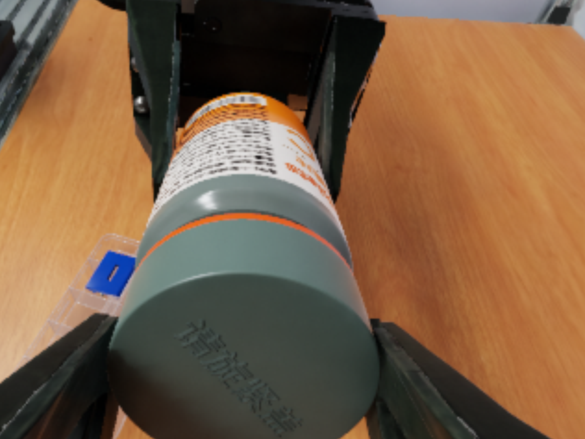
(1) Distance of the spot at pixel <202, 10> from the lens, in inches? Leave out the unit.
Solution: 6.9
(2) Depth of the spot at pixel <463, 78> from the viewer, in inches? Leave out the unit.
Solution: 22.2
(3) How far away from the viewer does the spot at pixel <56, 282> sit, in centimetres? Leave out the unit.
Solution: 30.7
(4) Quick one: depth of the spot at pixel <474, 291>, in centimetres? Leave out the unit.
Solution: 36.6
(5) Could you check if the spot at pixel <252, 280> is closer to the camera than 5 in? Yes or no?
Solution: yes
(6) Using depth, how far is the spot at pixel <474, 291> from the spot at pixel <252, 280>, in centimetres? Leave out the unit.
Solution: 32.8
